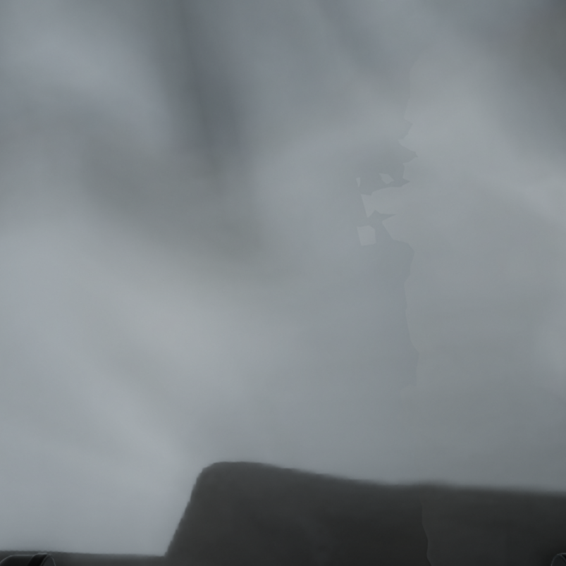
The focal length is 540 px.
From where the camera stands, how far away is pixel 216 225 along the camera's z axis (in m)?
0.110

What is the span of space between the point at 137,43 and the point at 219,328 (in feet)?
0.210

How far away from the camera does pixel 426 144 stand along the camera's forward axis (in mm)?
107

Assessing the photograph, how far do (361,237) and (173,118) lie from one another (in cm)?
4.7

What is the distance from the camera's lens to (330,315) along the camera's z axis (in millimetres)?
100

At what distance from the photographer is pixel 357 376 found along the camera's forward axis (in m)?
0.099

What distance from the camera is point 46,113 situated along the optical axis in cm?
12.0

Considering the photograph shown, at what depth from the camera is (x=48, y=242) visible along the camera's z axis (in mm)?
109

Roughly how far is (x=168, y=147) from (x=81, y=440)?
0.062 m

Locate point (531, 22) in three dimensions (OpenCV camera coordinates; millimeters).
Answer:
(49, -51, 107)

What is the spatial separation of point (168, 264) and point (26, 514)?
5.4 cm

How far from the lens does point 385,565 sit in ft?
0.310

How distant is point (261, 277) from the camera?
0.103m

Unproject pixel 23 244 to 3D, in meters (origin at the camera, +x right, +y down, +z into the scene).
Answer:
(-0.053, -0.008, 0.110)

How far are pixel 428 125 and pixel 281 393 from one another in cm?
6.0

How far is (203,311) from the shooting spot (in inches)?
4.03

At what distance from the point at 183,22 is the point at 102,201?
43 mm

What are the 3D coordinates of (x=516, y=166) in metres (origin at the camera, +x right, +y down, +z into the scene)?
(0.045, -0.022, 0.102)
